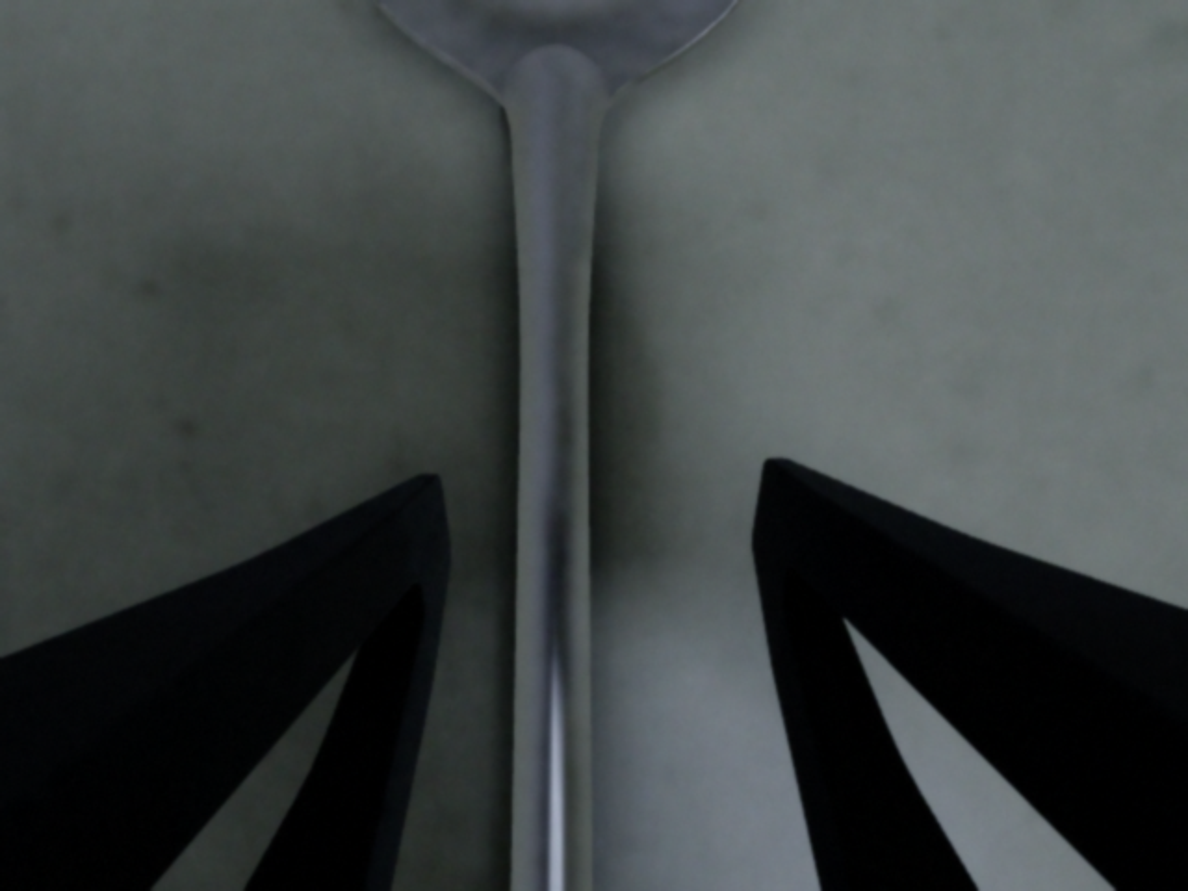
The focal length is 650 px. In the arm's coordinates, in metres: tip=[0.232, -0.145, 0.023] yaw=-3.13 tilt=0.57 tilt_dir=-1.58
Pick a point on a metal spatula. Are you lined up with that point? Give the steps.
Metal spatula: at (535, 62)
Spot straight below the gripper: (595, 495)
Offset right in the image ~ -0.010 m
Offset up in the image ~ 0.072 m
Image right, in the arm's axes = (cos(yaw), sin(yaw)) = (cos(-3.13), sin(-3.13)) = (-1.000, -0.012)
Image up, in the arm's axes = (-sin(yaw), cos(yaw)) = (0.012, -1.000)
Move = offset right * image right + offset up * image up = -0.010 * (-1.000, -0.012) + 0.072 * (0.012, -1.000) = (0.011, -0.072) m
Goal = tip + move = (0.232, -0.145) + (0.011, -0.072) = (0.243, -0.217) m
Distance to move = sqrt(0.011**2 + (-0.072)**2) = 0.073 m
Lined up (within 0.02 m)? 0.073 >= 0.02, so no
